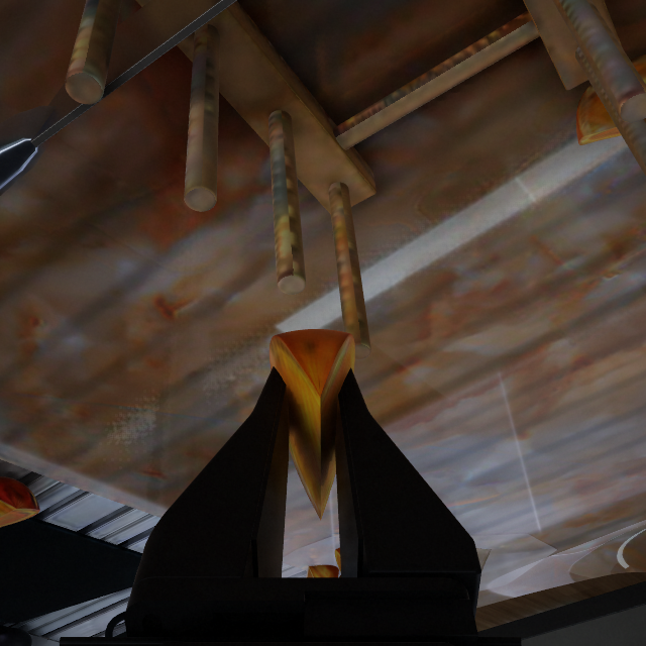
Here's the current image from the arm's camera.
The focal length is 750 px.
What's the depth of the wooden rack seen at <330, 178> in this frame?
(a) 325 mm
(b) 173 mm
a
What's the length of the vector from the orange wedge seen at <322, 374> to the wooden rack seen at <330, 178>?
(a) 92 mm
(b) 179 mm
b
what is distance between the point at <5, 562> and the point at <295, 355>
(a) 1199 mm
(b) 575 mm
b
